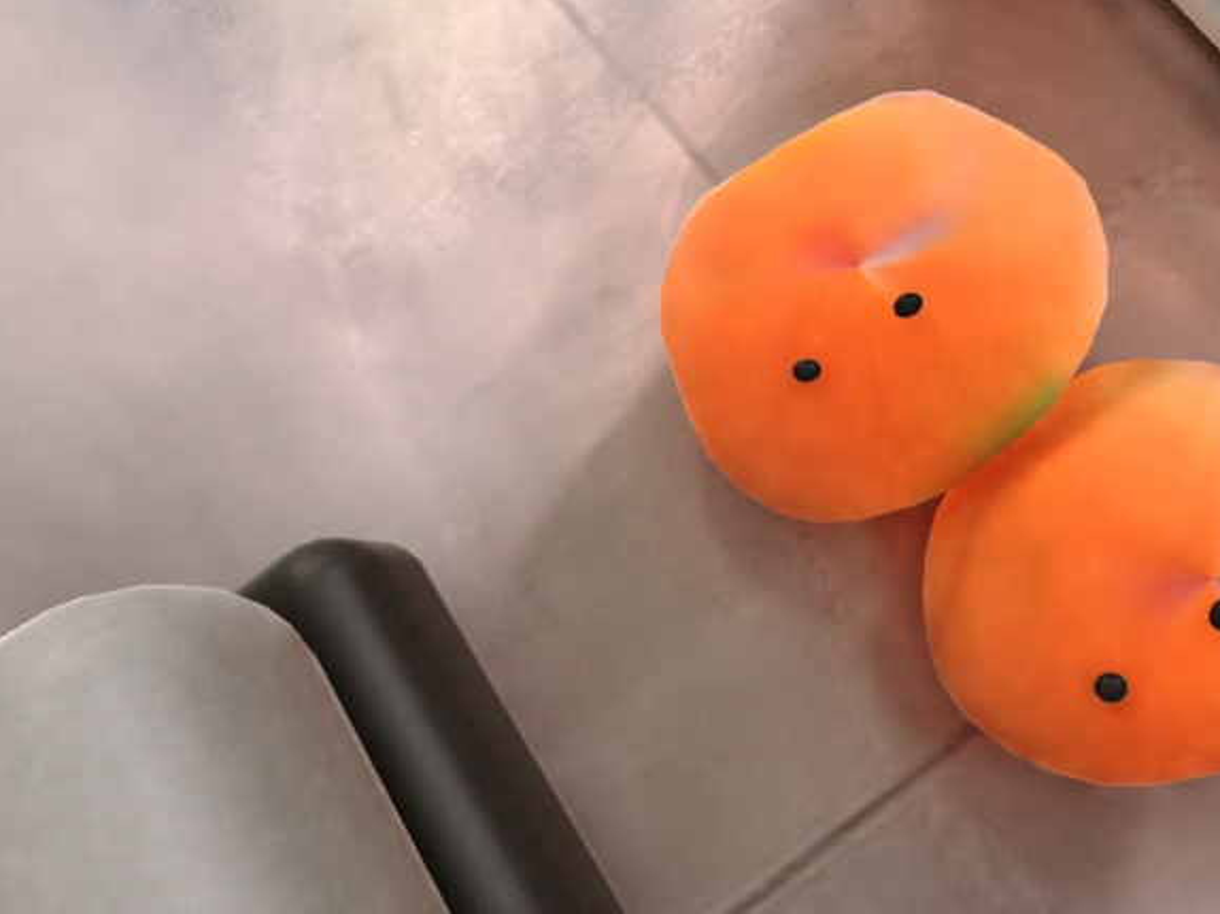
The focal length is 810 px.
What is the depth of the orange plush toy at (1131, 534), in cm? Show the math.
Real size ≈ 12.1 cm
Edges: (1131, 359), (1131, 785)
Size in pixels = 785 − 359 = 426 px
Depth = focal length × real size / size in pixels = 810 × 12.1 / 426 = 23.0 cm
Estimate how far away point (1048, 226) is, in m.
0.231
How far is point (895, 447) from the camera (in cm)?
23.7
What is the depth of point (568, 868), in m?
0.240
